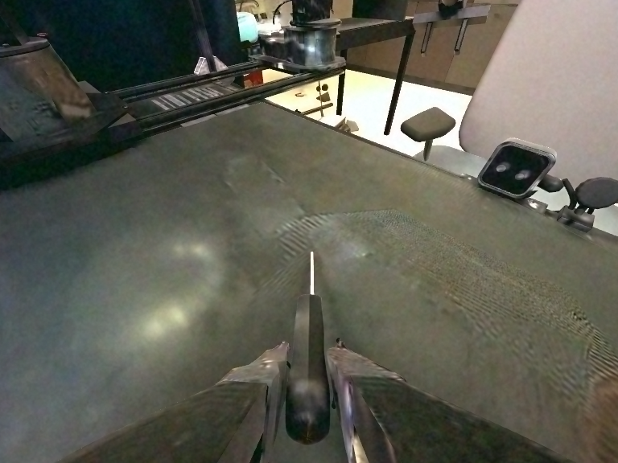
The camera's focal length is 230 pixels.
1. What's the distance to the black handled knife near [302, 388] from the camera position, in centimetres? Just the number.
6.3
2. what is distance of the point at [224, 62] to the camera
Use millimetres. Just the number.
565
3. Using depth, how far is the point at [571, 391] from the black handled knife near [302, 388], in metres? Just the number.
0.164
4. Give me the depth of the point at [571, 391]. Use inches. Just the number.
4.9
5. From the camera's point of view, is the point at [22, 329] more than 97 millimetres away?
yes
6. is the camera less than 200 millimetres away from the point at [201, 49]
no
